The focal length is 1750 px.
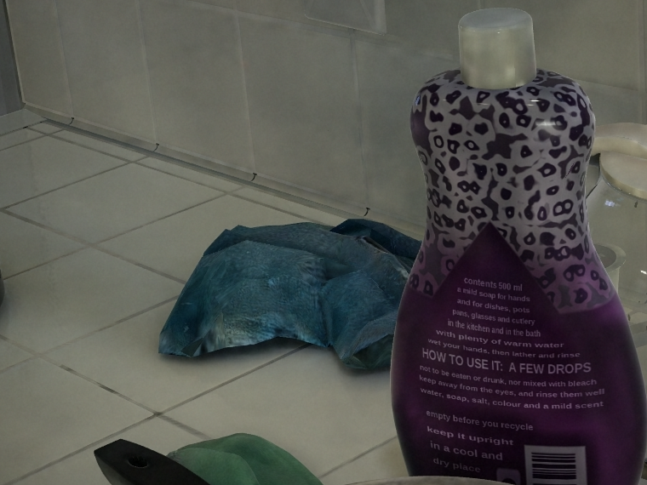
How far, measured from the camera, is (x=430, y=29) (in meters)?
1.012

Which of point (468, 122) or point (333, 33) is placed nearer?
point (468, 122)

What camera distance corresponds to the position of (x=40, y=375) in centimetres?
93.8

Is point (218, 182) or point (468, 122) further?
point (218, 182)

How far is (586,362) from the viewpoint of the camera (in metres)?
0.667

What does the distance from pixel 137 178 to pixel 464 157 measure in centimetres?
59.9

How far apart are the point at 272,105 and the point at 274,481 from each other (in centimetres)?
41.9

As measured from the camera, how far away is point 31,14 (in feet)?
4.420

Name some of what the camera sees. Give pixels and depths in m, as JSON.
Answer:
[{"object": "blue cloth", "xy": [360, 274], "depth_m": 0.944}, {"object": "purple dish soap bottle", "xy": [529, 276], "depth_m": 0.657}]

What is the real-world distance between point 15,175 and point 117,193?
0.321ft

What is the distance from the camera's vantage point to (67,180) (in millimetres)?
1229

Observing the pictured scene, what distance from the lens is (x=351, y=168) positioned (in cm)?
110.9

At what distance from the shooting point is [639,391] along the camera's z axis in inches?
26.83

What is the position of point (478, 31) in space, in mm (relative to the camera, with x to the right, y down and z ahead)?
(56, -76, 635)

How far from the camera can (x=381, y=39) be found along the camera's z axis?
3.439 feet

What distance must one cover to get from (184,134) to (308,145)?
0.456 ft

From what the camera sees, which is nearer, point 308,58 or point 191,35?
point 308,58

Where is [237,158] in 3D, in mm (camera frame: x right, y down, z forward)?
(-59, -57, 1201)
